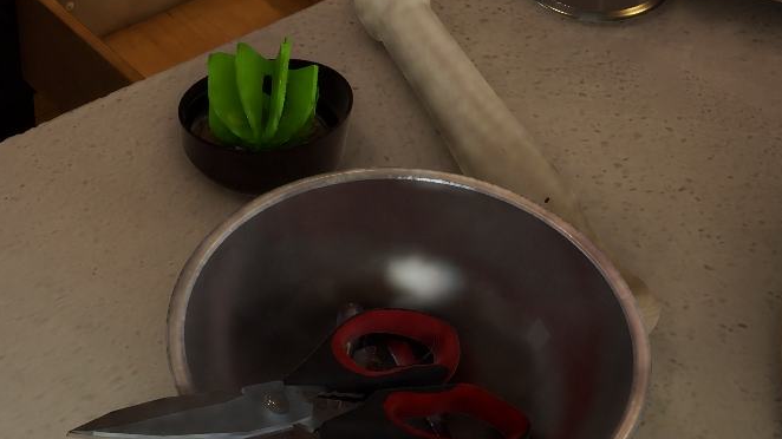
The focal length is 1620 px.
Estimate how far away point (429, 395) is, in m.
0.686
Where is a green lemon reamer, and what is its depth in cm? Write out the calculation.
Position in the image: (241, 70)
Edge pixels: (207, 96), (318, 92)
Span in pixels = √((318 − 207)² + (96 − 92)²) = 111 px
Actual span ≈ 5.6 cm
Depth = focal length × actual span ÷ span in pixels = 1620 × 5.6 ÷ 111 = 81.7 cm
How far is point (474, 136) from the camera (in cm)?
82.2
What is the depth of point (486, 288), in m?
0.746
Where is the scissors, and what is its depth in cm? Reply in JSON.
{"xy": [267, 407], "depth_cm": 63.2}
